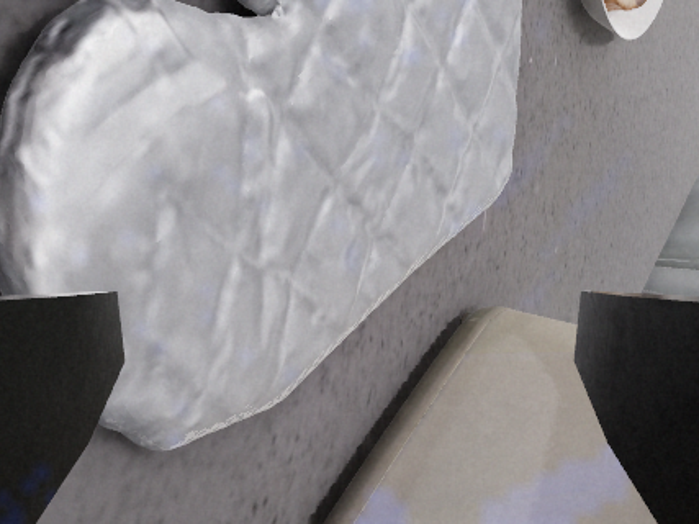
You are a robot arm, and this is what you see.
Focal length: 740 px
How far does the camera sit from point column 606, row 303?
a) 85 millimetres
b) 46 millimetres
a

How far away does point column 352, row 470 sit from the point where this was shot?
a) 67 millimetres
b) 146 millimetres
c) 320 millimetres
c

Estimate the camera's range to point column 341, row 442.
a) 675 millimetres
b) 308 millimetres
b

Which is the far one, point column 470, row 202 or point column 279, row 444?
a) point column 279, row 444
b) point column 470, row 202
b

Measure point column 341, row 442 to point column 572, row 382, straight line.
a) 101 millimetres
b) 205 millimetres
a

